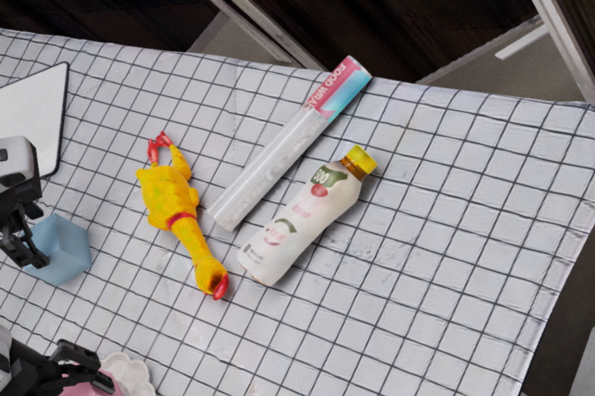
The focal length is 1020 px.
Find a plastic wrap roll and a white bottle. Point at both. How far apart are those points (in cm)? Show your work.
Plastic wrap roll: pixel (266, 165), depth: about 142.4 cm
White bottle: pixel (303, 220), depth: about 134.0 cm
Difference across the image: about 10.2 cm
Depth difference = 142.4 - 134.0 = 8.4 cm
Total distance = sqrt(difference across the image^2 + depth difference^2) = sqrt(10.2^2 + 8.4^2) = 13.2 cm
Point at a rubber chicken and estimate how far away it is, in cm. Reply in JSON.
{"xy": [179, 216], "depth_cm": 145.8}
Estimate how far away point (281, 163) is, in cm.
142.9
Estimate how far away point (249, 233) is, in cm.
144.7
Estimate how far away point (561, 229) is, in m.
1.228
